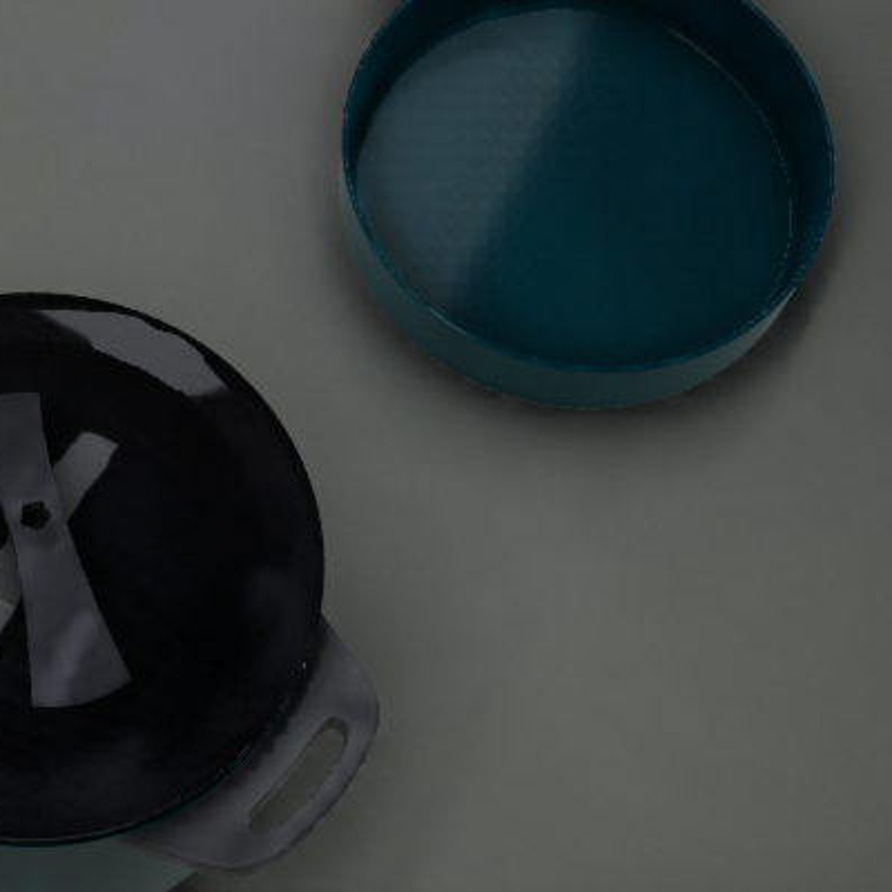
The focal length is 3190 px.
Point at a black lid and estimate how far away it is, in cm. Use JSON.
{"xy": [125, 531], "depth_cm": 61.3}
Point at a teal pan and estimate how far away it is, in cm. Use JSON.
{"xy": [625, 221], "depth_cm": 75.0}
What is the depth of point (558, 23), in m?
0.77
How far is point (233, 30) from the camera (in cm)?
76.6
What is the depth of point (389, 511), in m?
0.72
